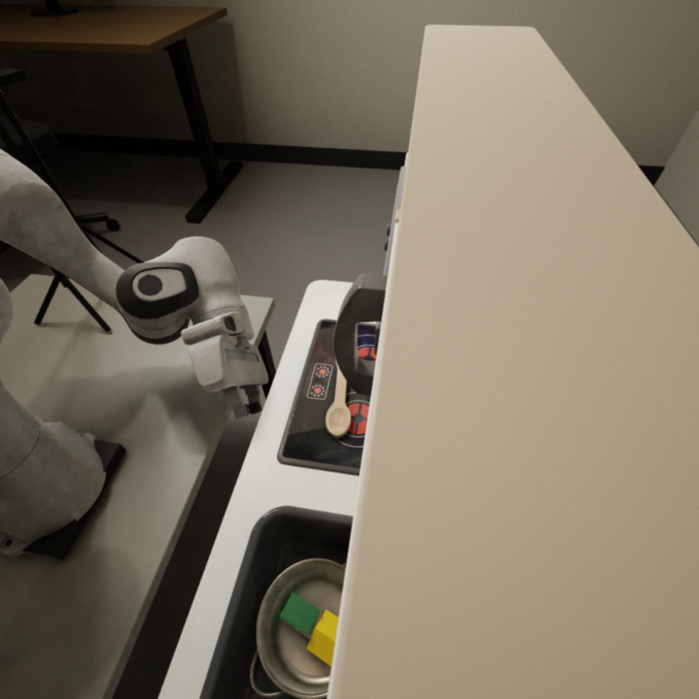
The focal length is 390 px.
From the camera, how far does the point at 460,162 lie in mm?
202

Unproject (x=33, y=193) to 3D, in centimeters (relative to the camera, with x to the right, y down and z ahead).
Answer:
(-43.9, -21.6, 53.6)

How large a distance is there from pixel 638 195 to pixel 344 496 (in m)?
0.42

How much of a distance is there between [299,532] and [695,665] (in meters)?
0.47

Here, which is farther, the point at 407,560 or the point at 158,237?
the point at 158,237

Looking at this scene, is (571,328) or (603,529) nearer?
(603,529)

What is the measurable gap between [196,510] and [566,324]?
1098 millimetres

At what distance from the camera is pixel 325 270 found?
1.68m

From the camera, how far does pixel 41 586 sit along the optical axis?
0.53 m

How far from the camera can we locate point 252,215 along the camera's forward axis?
6.522 feet

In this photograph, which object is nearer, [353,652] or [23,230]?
[353,652]

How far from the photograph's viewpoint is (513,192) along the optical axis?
18.1 cm

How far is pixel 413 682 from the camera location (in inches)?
2.65

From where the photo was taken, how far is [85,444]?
0.61m

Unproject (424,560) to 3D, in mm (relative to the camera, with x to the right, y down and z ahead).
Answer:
(15, 43, 80)

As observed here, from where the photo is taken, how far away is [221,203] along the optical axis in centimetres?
206.9

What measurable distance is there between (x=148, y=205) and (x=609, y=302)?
2.38 m

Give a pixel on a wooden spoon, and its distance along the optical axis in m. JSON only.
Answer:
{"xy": [342, 414], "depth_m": 0.553}

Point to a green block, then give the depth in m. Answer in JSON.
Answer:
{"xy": [299, 611], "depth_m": 0.423}
